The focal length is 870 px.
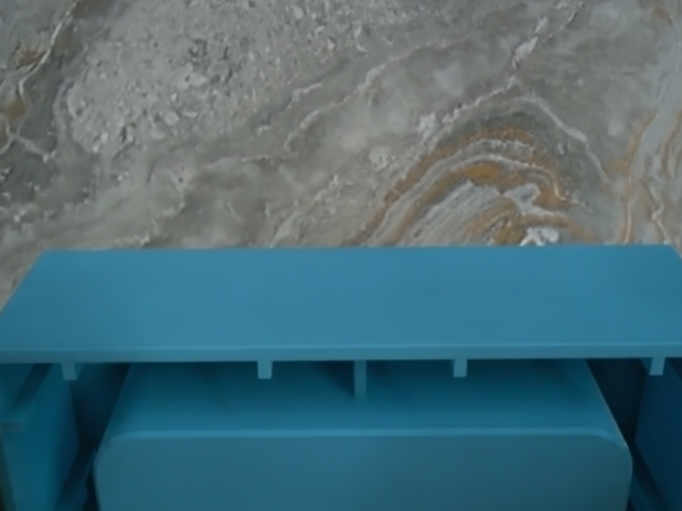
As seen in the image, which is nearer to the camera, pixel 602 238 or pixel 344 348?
pixel 344 348

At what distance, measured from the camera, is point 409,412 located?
0.251 feet

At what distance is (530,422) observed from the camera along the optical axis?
0.246ft

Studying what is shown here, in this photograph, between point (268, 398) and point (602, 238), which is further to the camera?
point (602, 238)

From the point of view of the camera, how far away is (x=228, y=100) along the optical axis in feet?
0.77

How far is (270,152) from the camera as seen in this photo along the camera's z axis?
23.1 cm

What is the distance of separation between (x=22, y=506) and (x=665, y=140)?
191 mm

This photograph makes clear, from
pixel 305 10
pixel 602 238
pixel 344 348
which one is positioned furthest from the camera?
pixel 305 10

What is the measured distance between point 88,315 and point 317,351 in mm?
20

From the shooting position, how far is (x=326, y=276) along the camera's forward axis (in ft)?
0.27

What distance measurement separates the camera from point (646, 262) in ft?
0.28

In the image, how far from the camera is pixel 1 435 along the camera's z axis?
2.90 inches

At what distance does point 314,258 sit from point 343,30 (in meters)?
0.17

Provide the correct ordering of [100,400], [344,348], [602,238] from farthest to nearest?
[602,238], [100,400], [344,348]

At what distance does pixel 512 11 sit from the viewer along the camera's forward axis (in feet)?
0.77

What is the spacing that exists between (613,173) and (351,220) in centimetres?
6.8

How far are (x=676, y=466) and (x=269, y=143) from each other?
0.16 metres

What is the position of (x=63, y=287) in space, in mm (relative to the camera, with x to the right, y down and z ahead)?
(-25, 3, 80)

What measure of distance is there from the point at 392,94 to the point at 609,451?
16.9cm

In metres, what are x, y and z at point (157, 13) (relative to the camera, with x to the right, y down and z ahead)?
(-0.052, -0.068, 0.244)

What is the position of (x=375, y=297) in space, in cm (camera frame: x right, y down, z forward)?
(0.3, 0.4, 7.8)

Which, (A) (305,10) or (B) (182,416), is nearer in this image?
(B) (182,416)

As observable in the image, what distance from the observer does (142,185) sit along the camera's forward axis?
9.12 inches
